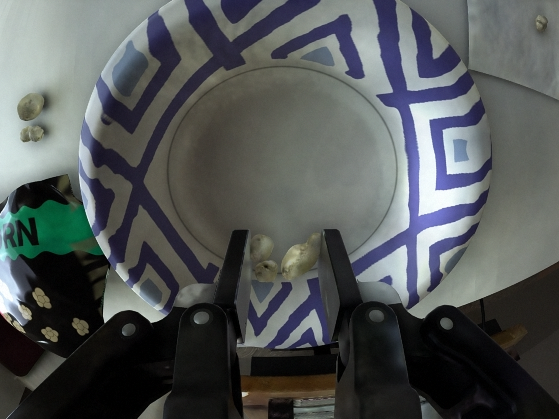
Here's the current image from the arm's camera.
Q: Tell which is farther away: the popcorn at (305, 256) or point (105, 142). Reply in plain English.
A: The popcorn at (305, 256), it's more distant.
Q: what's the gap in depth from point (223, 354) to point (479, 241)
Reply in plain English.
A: 8.2 cm behind.
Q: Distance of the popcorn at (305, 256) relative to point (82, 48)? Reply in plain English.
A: Best guess: 13.1 cm.
